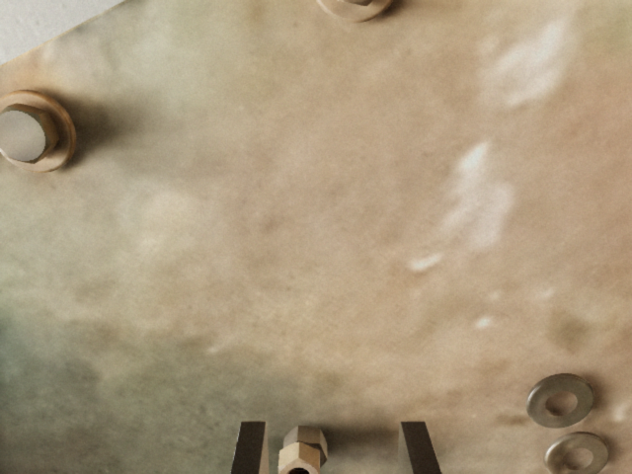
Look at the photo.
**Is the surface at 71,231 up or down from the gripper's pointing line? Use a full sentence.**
In the gripper's own frame, pointing straight at the surface at 71,231 requires the gripper to move up.

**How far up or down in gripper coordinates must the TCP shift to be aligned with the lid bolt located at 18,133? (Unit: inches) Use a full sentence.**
The up/down move of the end effector in its own frame that lines it up with the lid bolt located at 18,133 is 3.2 inches up.

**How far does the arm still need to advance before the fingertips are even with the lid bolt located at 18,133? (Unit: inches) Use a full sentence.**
To be level with the lid bolt located at 18,133, the gripper must still advance 1.0 inches.

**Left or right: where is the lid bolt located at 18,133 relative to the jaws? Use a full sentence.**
The lid bolt located at 18,133 is positioned to the gripper's left.

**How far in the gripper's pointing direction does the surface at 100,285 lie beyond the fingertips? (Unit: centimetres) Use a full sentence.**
Projected onto the approach axis, the distance from the fingertips to the surface at 100,285 comes to 4.0 centimetres.

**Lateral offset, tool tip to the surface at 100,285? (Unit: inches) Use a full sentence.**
The lateral move that lines the hand up with the surface at 100,285 is 3.0 inches left.

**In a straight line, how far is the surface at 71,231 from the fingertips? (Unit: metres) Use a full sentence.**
The distance from the fingertips to the surface at 71,231 is 0.103 metres.

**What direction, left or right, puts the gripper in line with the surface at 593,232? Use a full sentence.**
To grasp the surface at 593,232, the jaws have to slide right.

